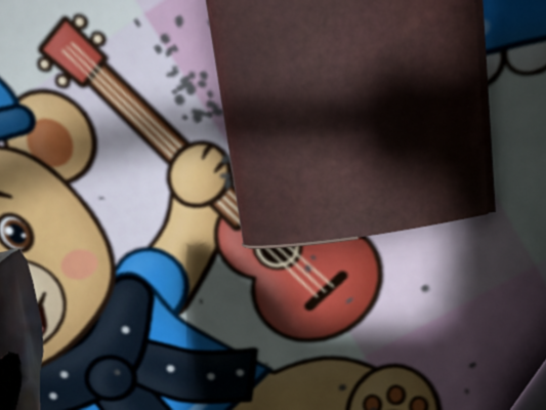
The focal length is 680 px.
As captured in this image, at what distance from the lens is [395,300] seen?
0.416 feet

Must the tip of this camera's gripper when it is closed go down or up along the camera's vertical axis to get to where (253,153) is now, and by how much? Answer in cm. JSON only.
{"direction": "up", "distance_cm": 2.0}

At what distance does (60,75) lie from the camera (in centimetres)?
12.1

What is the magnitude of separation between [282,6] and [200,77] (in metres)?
0.021

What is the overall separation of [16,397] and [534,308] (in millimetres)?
93

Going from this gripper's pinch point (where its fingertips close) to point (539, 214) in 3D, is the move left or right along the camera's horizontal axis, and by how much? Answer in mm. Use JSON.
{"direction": "right", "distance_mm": 45}

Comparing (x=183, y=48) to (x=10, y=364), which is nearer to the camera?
(x=10, y=364)

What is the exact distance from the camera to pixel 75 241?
12.9 cm

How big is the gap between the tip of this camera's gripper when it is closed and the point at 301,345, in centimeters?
5.5

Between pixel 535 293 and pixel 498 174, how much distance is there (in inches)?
0.94

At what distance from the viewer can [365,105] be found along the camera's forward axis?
0.112 meters

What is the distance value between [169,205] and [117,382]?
0.038 meters

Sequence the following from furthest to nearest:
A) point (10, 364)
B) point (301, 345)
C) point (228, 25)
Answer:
point (301, 345)
point (228, 25)
point (10, 364)

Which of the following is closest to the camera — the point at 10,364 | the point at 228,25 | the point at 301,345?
the point at 10,364

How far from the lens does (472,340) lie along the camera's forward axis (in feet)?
0.419

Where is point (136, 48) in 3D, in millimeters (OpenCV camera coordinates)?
(-24, -27, 119)

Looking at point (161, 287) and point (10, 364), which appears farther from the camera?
point (161, 287)

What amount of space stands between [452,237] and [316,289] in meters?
0.027

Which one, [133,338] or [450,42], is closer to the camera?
[450,42]

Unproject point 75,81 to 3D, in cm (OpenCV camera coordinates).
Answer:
(-3.5, -2.2, 12.2)

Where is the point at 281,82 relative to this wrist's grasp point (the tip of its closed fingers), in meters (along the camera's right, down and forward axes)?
(-0.002, -0.031, 0.034)

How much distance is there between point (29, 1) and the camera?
0.390 feet

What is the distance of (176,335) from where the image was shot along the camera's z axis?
0.132m

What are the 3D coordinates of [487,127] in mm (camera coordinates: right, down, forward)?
(37, -13, 117)

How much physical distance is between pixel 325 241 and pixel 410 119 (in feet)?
0.082

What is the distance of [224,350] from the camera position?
5.20 inches

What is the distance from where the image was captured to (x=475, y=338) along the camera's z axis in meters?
0.128
